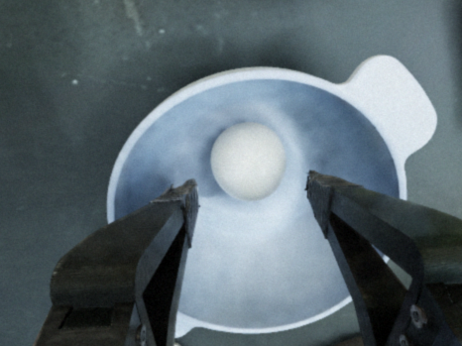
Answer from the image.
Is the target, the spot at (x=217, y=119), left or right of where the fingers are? Left
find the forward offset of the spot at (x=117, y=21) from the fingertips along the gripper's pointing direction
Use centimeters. 4.4 cm
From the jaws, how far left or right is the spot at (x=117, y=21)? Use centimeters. Left 6.1 cm
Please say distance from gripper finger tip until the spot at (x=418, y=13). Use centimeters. 11.3 cm
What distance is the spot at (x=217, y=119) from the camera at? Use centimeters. 16.4 cm
